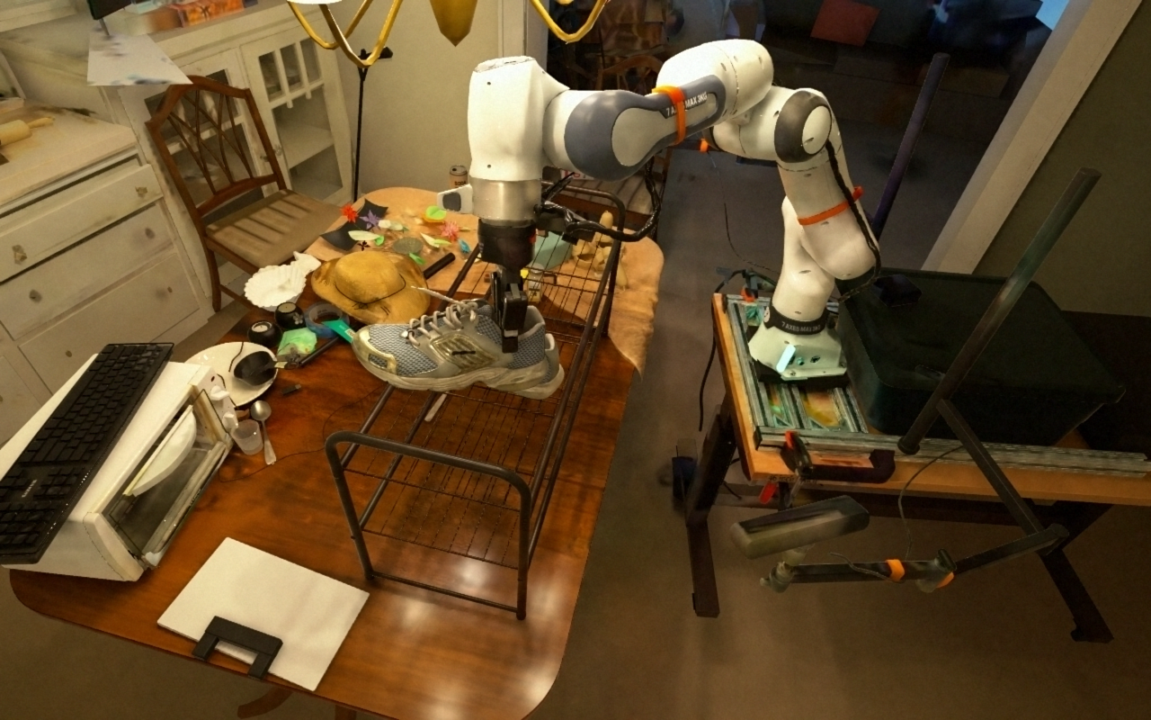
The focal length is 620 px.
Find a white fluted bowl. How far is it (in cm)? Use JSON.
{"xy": [276, 287], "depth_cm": 168.9}
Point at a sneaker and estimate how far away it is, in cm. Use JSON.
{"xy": [443, 348], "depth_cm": 82.9}
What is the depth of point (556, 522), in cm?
123.9
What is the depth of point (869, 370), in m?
1.340
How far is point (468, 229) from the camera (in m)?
1.962
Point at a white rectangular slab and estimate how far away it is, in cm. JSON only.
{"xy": [284, 601], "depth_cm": 107.5}
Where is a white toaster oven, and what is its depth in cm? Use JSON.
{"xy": [179, 423], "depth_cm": 109.7}
